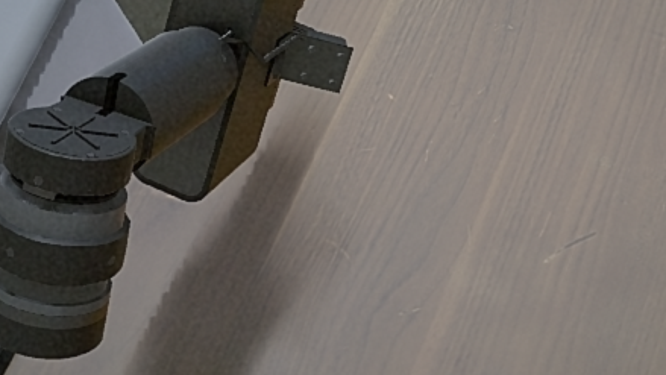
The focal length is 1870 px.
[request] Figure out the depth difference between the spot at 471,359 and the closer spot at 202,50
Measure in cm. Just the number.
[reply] 16.6
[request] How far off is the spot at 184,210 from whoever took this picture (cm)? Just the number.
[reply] 113.4
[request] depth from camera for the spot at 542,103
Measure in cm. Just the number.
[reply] 117.1
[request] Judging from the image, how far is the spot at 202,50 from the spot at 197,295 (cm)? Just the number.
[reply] 22.6
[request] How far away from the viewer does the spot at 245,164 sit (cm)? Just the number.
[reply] 114.9
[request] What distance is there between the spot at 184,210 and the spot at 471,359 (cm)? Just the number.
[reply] 19.5
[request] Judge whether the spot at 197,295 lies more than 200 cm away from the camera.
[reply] no
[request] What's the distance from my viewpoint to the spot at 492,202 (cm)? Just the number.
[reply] 113.8
